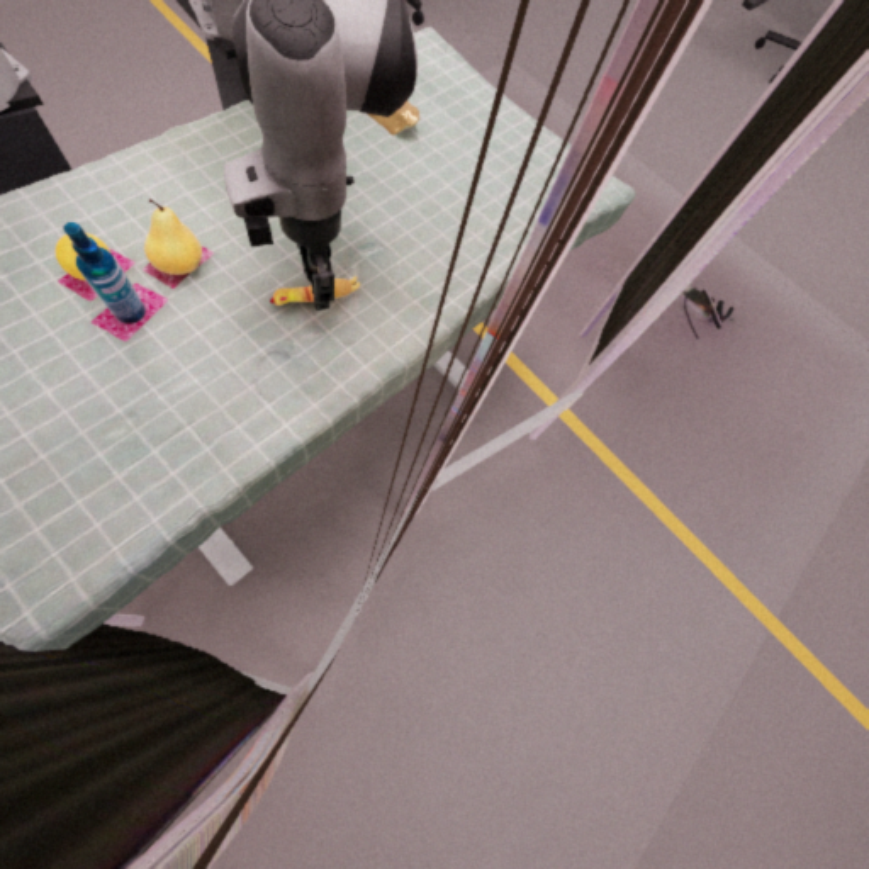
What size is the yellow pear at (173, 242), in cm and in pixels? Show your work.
Actual size ~ 7.8 cm
Edge pixels: (170, 274), (176, 217)
Size in the image = sqrt((176 - 170)**2 + (274 - 217)**2) = 57 px
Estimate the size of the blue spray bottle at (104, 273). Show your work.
Actual size ~ 12.1 cm
Edge pixels: (85, 248), (139, 320)
Size in the image = sqrt((139 - 85)**2 + (320 - 248)**2) = 90 px
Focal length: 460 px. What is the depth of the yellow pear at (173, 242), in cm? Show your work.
Depth = focal length * actual size / size in the image = 460 * 7.8 / 57 = 62.9 cm
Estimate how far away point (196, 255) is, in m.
0.671
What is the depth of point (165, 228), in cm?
63.2
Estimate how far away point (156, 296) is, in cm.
66.7
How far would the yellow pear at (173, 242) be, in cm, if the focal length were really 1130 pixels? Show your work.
Depth = focal length * actual size / size in the image = 1130 * 7.8 / 57 = 154.6 cm
